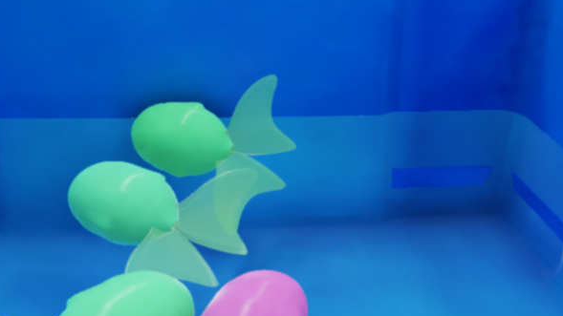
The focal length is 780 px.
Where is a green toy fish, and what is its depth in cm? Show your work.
Pixel: (157, 228)
Opposite edges: (77, 219), (234, 227)
Size in pixels = sqrt((234 - 77)^2 + (227 - 219)^2) = 157 px
Actual size ≈ 3.1 cm
Depth = focal length * actual size / size in pixels = 780 * 3.1 / 157 = 15.4 cm
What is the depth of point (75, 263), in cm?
18.7
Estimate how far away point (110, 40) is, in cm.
18.4
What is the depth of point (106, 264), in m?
0.19
